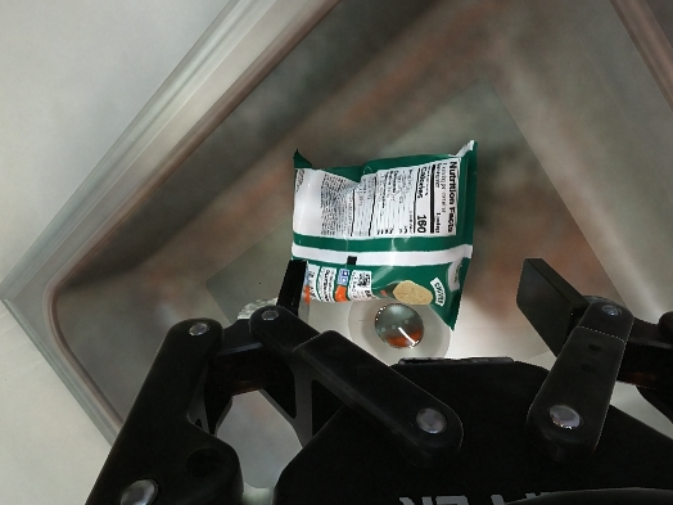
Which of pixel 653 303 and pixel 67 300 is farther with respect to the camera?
pixel 67 300

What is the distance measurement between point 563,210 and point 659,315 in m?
0.096

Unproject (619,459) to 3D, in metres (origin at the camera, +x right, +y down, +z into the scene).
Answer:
(0.053, 0.038, 0.070)

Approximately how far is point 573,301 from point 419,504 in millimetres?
89

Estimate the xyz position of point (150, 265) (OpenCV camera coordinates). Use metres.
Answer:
(-0.179, 0.013, 0.401)

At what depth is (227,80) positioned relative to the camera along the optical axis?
0.208 meters

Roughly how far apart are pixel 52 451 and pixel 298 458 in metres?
0.453

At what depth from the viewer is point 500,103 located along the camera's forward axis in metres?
0.263

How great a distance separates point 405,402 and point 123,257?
330mm

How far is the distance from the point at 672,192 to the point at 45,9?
359 millimetres

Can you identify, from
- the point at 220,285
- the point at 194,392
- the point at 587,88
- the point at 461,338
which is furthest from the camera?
the point at 220,285

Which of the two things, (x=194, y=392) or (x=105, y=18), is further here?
(x=105, y=18)

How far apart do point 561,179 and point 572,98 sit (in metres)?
0.051

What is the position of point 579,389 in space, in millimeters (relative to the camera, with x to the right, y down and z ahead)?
(49, 28, 78)

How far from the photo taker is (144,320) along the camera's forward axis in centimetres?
40.3

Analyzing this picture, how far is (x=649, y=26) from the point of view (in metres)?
0.137

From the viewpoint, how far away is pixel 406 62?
0.266 metres

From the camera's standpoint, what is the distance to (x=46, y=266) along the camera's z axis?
1.029 feet

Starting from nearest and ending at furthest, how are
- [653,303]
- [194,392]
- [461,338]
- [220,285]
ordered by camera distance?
[194,392]
[653,303]
[461,338]
[220,285]

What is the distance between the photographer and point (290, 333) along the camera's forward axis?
10.6 centimetres

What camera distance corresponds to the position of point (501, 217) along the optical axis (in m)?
0.284

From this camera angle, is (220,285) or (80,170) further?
(220,285)

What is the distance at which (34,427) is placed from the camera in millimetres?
402
